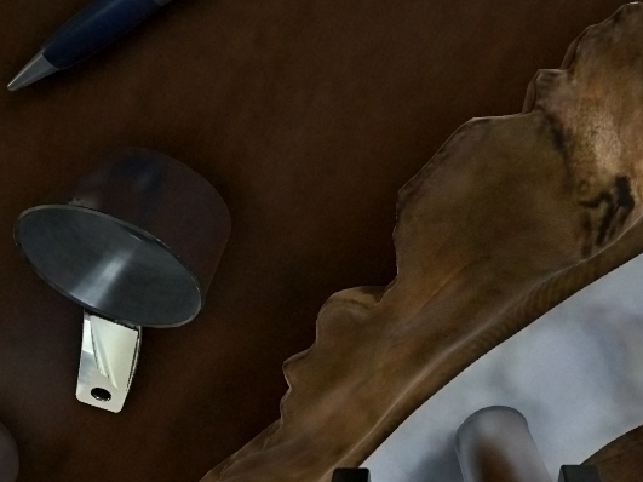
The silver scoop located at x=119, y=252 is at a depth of 203 millimetres.
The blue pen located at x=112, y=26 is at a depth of 171 millimetres.
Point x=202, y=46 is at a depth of 181 millimetres.
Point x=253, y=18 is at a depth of 176 millimetres.
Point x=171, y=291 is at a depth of 198 millimetres.
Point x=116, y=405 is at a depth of 239 millimetres.
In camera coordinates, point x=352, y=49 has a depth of 177 millimetres.
